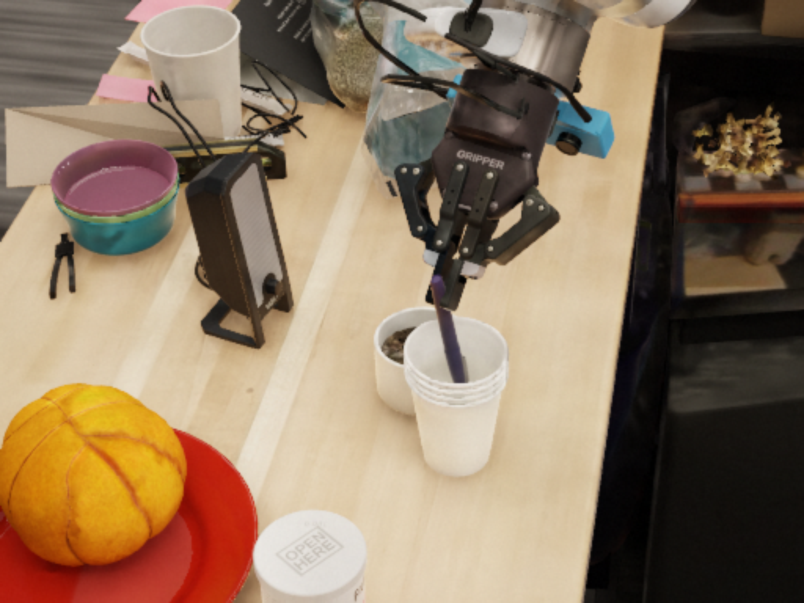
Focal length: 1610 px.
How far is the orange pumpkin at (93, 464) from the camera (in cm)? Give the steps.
True size ≈ 13.4 cm
Edge pixels: (93, 385), (93, 564)
Size in pixels = 564 − 385 = 179 px
Depth = focal length × true size ÷ size in pixels = 1610 × 13.4 ÷ 179 = 120.5 cm
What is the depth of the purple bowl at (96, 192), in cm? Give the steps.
True size ≈ 11.5 cm
Edge pixels: (52, 178), (175, 178)
Size in pixels = 175 − 52 = 123 px
Depth = focal length × true size ÷ size in pixels = 1610 × 11.5 ÷ 123 = 150.5 cm
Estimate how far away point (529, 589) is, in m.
1.202
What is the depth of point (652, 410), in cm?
233.0
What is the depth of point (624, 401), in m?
2.195
